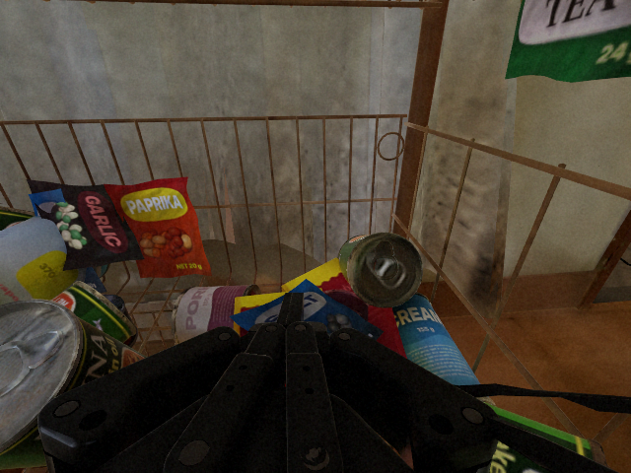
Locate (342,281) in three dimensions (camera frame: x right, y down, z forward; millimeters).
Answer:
(25, 41, 245)

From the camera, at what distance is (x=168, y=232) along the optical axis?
24.0 cm

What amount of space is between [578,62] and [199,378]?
0.198 metres

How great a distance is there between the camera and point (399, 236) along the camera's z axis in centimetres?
19.0

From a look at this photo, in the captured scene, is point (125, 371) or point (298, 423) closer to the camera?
point (298, 423)

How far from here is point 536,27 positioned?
12.8 centimetres

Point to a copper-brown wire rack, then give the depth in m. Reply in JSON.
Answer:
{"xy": [420, 91], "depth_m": 0.245}

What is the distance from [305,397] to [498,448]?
0.251 feet

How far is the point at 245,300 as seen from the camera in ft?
0.661

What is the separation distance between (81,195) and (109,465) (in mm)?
250

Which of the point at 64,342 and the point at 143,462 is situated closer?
the point at 143,462

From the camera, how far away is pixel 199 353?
9.7 centimetres

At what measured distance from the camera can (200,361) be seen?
0.097 metres

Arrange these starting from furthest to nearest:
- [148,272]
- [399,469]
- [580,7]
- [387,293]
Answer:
[148,272] → [387,293] → [580,7] → [399,469]

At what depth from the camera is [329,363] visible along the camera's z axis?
10.6 centimetres

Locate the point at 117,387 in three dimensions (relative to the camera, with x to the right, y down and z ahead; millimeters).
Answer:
(-59, 45, 81)

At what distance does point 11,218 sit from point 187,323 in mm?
194

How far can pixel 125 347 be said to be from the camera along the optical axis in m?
0.136
